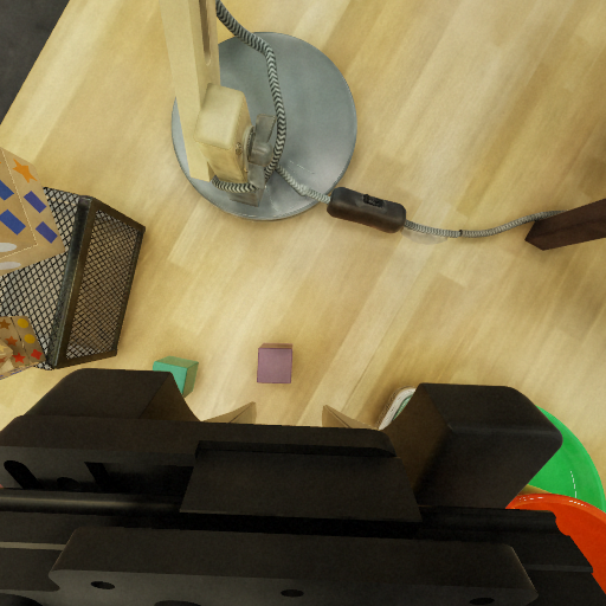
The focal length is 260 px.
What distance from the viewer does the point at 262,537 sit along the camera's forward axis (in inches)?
1.08

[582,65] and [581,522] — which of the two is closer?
[581,522]

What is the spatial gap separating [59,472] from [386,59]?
0.31m

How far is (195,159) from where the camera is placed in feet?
0.48

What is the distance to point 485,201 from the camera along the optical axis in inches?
8.92

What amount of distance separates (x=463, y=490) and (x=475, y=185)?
0.25m

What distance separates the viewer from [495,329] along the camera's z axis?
0.23 meters

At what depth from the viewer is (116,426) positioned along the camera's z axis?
37 mm

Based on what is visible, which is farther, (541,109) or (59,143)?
(541,109)

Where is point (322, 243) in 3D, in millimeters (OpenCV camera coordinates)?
(15, -49, 220)

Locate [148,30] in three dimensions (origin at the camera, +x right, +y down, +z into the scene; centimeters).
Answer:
(-12.9, -22.5, 21.5)

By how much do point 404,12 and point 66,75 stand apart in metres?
0.28

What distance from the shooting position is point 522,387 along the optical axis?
22.6 centimetres

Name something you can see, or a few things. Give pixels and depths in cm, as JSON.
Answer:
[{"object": "purple cube", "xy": [276, 372], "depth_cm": 19.1}, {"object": "lamp power cord", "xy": [511, 225], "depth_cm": 22.1}, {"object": "black mesh basket", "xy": [78, 279], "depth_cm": 15.4}]

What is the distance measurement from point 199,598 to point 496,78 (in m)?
0.34

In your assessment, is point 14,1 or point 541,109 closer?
point 541,109

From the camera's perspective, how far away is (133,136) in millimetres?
213

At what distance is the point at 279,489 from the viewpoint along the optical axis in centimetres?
3.3
